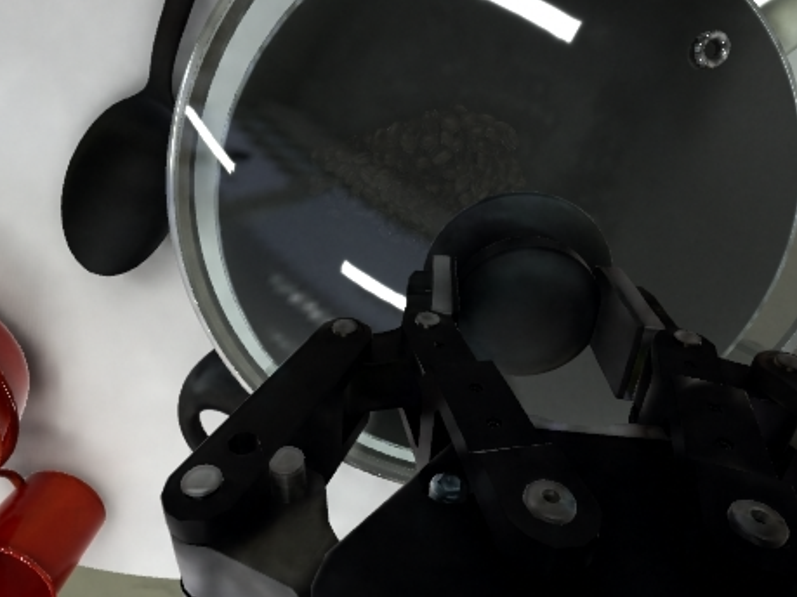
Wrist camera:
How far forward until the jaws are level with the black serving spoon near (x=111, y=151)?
16.3 centimetres
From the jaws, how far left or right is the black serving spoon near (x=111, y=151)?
22.1 centimetres left
